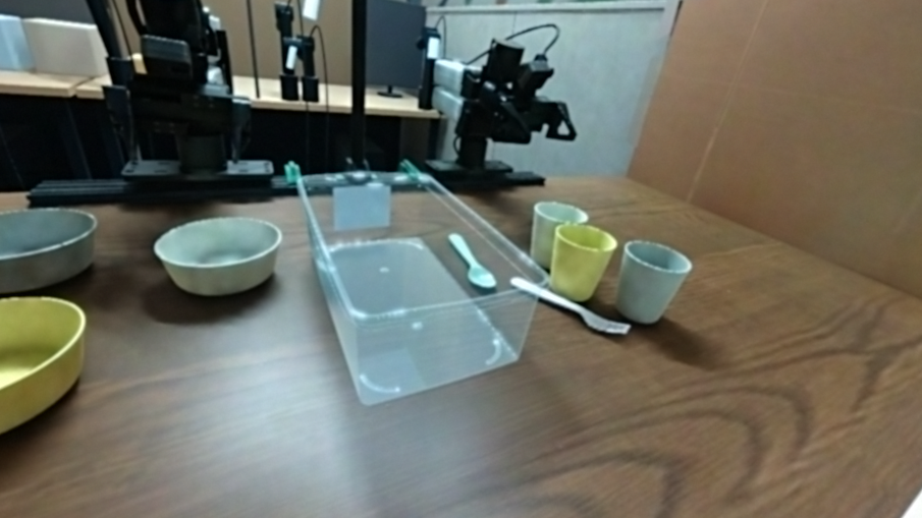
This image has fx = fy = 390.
**Question:** Please check if the clear plastic container located at (451, 280)'s width goes beyond 8 centimeters.
**Answer:** Yes

**Question:** Is the yellow cup located at (577, 269) small enough across to fit a 3 centimeters opening?
**Answer:** No

**Question:** What's the camera depth reading for the yellow cup located at (577, 269), in cm? Reply in plain English.
**Answer:** The depth of the yellow cup located at (577, 269) is 47.8 centimeters.

**Question:** Need the yellow cup located at (577, 269)'s length. Report lengths in cm. Reply in plain English.
**Answer:** The actual length of the yellow cup located at (577, 269) is close to 10.4 centimeters.

**Question:** Check the length of the blue-grey cup located at (646, 279). Report lengths in cm. Reply in plain English.
**Answer:** Measured along its longest side, the blue-grey cup located at (646, 279) is about 10.3 centimeters.

